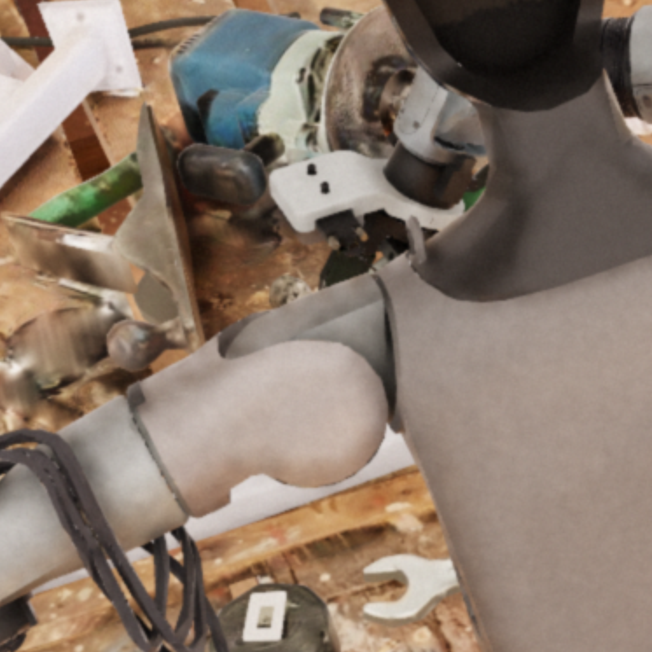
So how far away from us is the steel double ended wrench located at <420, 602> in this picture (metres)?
1.176 m from the camera.
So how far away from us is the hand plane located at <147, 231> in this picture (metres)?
1.453 m from the camera.
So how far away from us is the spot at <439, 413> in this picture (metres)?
0.880 m from the camera.
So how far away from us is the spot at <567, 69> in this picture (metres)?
0.903 m from the camera.
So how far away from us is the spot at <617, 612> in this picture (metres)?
0.917 m from the camera.
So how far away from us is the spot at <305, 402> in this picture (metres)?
0.894 m from the camera.
